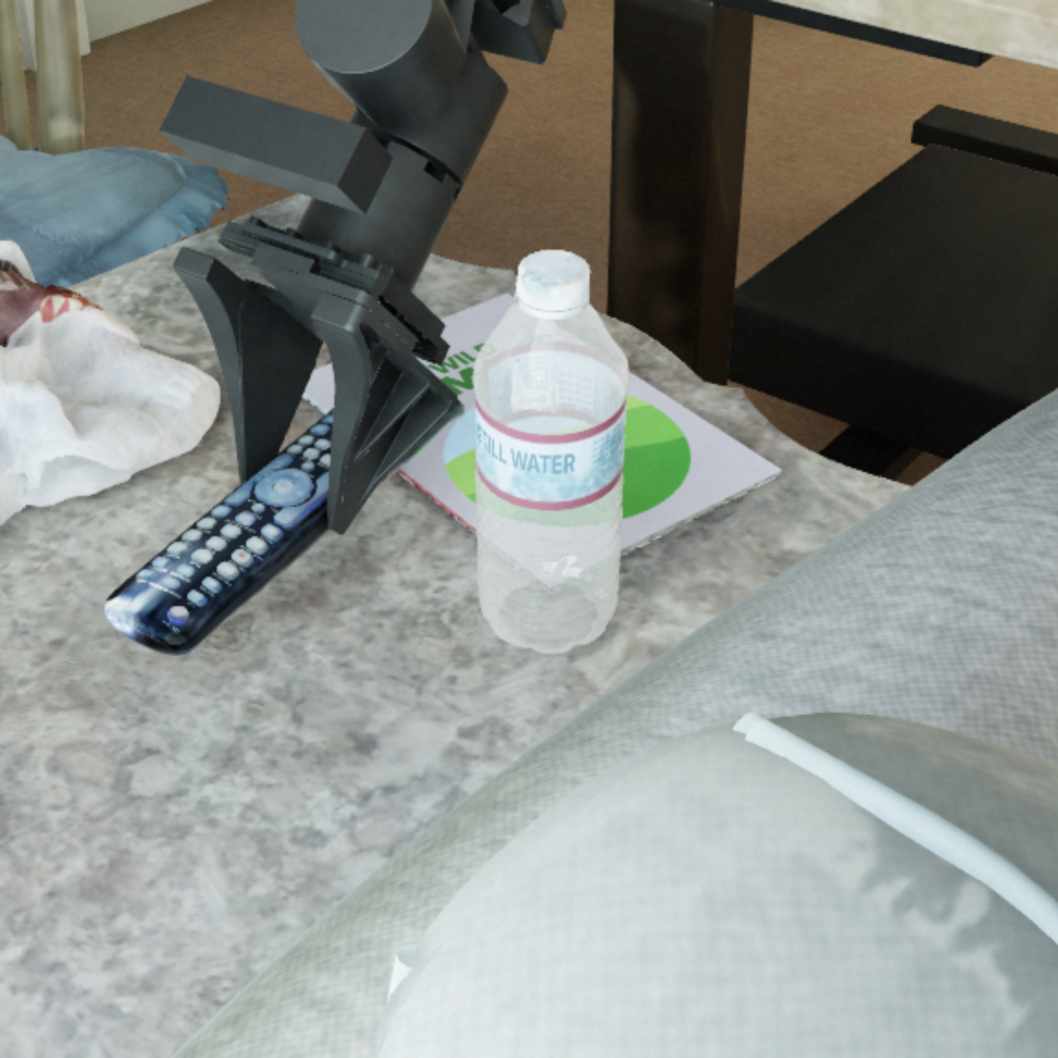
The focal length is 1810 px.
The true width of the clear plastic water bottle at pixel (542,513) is 0.062m.
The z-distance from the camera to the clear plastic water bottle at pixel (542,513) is 0.756m.
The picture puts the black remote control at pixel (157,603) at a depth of 0.751m.
